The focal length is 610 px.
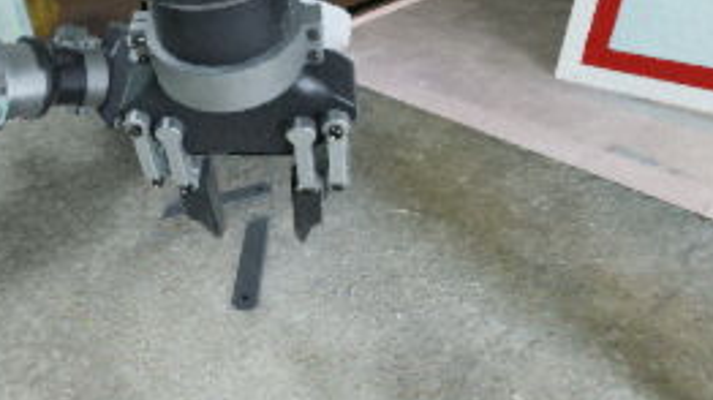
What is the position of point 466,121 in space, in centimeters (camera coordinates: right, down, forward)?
(31.3, -26.8, 210.4)

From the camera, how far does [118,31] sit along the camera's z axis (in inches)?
18.53

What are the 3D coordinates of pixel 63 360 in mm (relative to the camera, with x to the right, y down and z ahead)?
(-180, 99, 355)

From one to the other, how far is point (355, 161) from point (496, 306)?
175 mm

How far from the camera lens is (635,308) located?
0.437 meters

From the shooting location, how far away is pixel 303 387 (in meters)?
0.363

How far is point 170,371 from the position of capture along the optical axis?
0.359 metres

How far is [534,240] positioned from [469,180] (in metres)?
0.075

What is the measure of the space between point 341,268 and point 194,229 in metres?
0.114

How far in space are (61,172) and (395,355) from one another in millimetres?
326

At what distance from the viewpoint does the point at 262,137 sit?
242 mm

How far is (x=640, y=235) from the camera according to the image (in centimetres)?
49.4

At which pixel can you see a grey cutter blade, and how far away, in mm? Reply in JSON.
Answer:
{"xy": [251, 284], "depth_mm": 418}

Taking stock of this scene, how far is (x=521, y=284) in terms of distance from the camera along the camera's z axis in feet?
1.460

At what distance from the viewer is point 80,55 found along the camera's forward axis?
0.450 m
